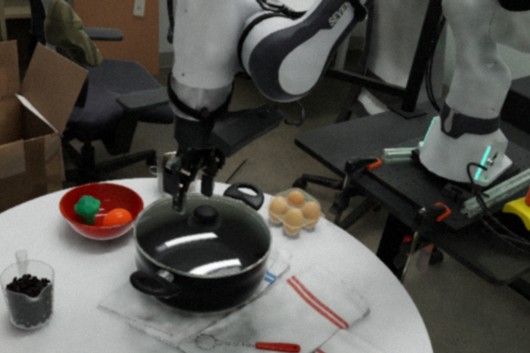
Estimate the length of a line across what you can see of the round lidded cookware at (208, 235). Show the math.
True size ≈ 24.3 cm
Edge pixels: (133, 235), (272, 235)
Size in the image = 272 - 133 = 139 px
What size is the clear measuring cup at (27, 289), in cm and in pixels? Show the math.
True size ≈ 12.3 cm
Edge pixels: (27, 253), (27, 329)
Size in the image = 329 - 253 = 76 px
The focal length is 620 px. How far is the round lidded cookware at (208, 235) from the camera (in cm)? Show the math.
Depth = focal length × true size / size in the image = 620 × 24.3 / 139 = 108.4 cm
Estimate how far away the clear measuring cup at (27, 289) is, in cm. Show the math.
Depth = focal length × true size / size in the image = 620 × 12.3 / 76 = 100.3 cm
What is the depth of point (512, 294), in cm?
239.8
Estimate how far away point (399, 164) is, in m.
1.39
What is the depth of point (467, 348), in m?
2.12
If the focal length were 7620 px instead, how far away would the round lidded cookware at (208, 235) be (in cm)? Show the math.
Depth = focal length × true size / size in the image = 7620 × 24.3 / 139 = 1332.1 cm
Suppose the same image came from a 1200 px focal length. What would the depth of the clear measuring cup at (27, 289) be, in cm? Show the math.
Depth = focal length × true size / size in the image = 1200 × 12.3 / 76 = 194.2 cm
